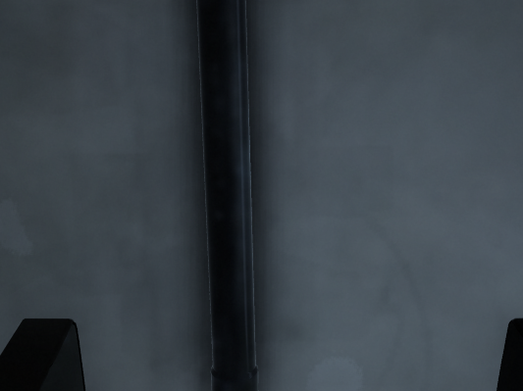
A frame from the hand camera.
What's the sideways correction so the jaws line up with the point at <128, 60> (m)? Round it. 0.03 m left
on the wrist cam picture how far up or down is the point at <213, 128> from where the fingers aim
I need it in m. Round it. 0.02 m up
After going 0.1 m forward, am I still short of the point at <128, 60>? (Y/N) N
How far away from the fingertips is the point at <402, 22> (m)? Round it. 0.08 m
